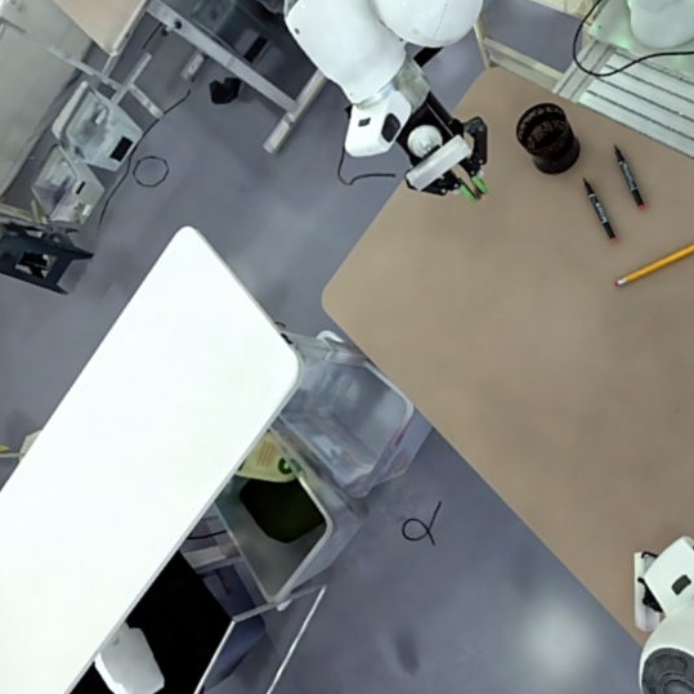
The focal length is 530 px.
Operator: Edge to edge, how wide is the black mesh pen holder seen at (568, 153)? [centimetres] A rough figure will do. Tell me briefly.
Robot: 8cm or so.
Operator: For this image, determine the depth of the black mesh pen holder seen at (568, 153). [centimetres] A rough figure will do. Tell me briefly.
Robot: 88cm from the camera.
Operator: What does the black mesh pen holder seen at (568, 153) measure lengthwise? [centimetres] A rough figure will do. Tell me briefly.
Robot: Looks like 12cm.
